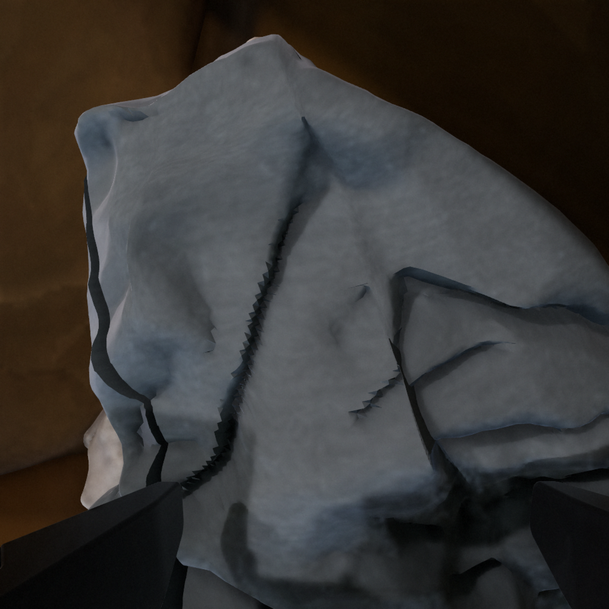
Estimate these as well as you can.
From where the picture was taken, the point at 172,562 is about 9 cm away.
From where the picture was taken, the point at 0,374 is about 36 cm away.
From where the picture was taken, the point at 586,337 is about 11 cm away.
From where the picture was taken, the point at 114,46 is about 26 cm away.
